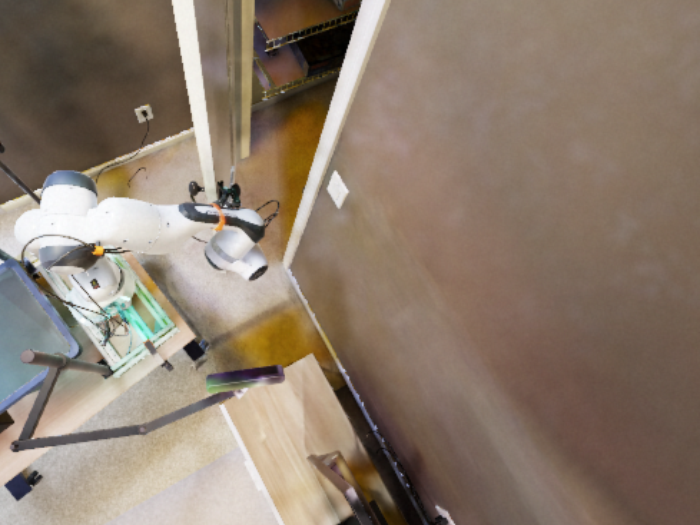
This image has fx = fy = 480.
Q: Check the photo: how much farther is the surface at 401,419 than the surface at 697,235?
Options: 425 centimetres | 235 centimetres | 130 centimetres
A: 130 centimetres
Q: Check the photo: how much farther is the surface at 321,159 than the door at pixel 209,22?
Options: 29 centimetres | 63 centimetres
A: 29 centimetres
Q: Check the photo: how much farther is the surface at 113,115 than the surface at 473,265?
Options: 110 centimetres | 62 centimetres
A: 110 centimetres
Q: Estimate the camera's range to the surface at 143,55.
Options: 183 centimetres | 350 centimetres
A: 183 centimetres
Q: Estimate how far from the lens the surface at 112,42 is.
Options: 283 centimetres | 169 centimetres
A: 169 centimetres
